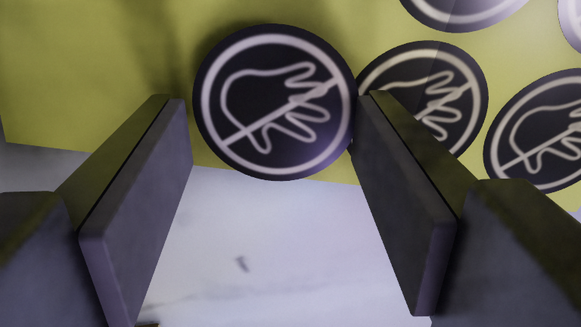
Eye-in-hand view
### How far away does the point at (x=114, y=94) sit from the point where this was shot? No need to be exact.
about 9 centimetres

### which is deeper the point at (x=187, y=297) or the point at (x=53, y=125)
the point at (x=187, y=297)

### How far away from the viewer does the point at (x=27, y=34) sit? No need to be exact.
about 9 centimetres

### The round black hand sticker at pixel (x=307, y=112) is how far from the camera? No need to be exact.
about 9 centimetres

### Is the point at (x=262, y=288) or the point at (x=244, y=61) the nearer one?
the point at (x=244, y=61)

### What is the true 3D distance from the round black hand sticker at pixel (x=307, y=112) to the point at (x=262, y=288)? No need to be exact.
about 8 centimetres

